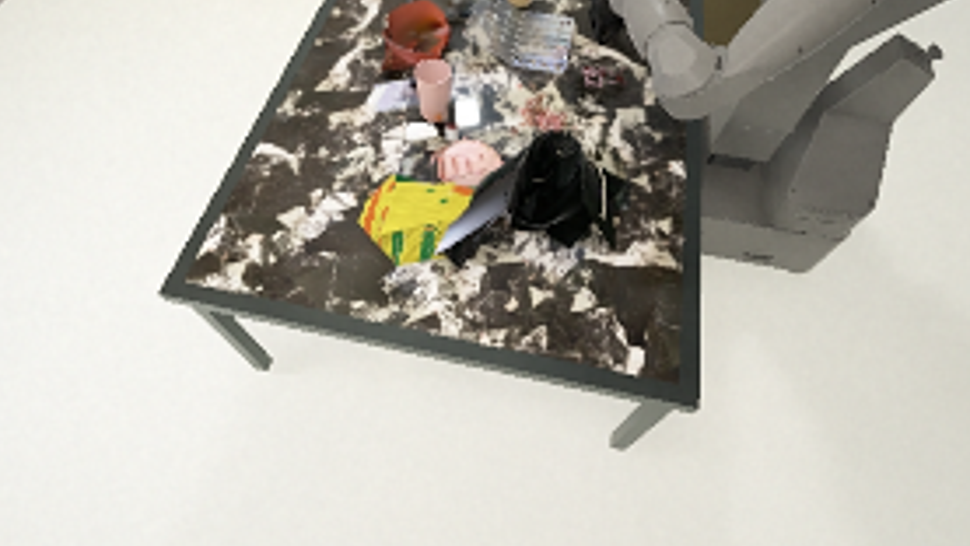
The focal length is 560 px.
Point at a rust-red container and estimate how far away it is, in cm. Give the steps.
Position in the image: (407, 36)
Edge pixels: (382, 35), (451, 35)
Apparent size = 451 - 382 = 69 px
Physical size ≈ 17.7 cm
Distance from the camera = focal length × physical size / apparent size = 560 × 17.7 / 69 = 143.7 cm
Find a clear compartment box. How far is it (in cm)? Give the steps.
Position in the image: (541, 47)
Edge pixels: (469, 16), (563, 49)
Apparent size = √((563 - 469)² + (49 - 16)²) = 100 px
Physical size ≈ 25.5 cm
Distance from the camera = focal length × physical size / apparent size = 560 × 25.5 / 100 = 142.8 cm
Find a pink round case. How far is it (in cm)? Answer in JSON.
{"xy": [474, 155], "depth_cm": 126.5}
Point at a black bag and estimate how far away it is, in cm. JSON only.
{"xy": [562, 155], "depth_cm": 122.4}
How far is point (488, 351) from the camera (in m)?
1.031
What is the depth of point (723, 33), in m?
2.001
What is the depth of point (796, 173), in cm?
139.8
